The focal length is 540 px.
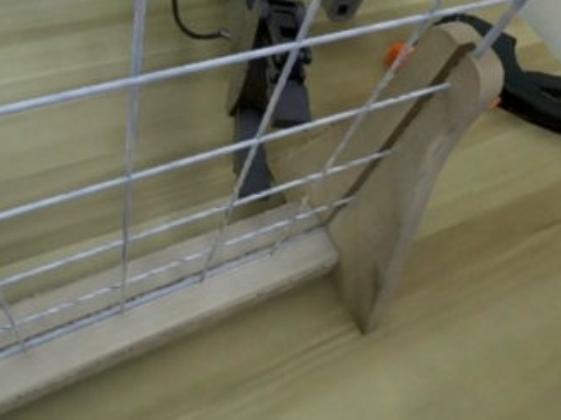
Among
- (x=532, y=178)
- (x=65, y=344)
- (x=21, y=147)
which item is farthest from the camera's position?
(x=532, y=178)

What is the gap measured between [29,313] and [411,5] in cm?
45.4

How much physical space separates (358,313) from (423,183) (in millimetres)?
116

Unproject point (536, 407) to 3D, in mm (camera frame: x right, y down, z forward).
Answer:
(163, 127, 372)

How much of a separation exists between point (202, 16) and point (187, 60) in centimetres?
5.6

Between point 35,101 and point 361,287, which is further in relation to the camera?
point 361,287

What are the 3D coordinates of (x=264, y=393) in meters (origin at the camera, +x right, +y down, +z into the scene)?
(-0.010, 0.108, 0.324)

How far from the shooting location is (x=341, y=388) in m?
0.339

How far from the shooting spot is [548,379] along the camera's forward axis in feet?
1.261

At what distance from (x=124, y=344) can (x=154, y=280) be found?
0.040 meters

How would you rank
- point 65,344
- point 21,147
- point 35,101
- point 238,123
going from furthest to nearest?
point 21,147
point 238,123
point 65,344
point 35,101

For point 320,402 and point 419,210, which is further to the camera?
point 320,402

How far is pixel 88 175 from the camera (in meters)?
0.356

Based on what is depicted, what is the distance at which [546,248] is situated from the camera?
0.440 meters

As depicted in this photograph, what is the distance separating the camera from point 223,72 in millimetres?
434

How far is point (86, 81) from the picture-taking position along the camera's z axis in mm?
392

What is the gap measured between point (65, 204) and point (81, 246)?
0.107ft

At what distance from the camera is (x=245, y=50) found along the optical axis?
29.2 centimetres

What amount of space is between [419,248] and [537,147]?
172mm

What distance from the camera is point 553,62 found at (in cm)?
56.0

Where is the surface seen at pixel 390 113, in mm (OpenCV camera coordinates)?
(54, -48, 271)

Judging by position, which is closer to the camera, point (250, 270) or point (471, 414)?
point (250, 270)

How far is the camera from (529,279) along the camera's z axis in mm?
421
